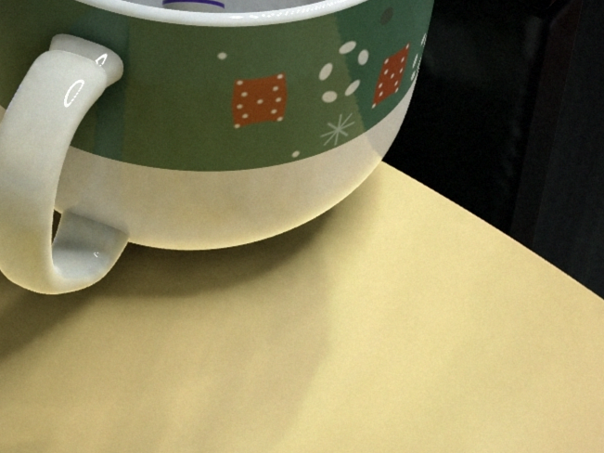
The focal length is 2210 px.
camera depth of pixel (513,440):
52.1 centimetres.
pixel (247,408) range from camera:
52.1 centimetres.
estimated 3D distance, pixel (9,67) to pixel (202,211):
5.6 centimetres.
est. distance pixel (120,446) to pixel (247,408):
3.2 centimetres.
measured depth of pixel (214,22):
48.5 centimetres.
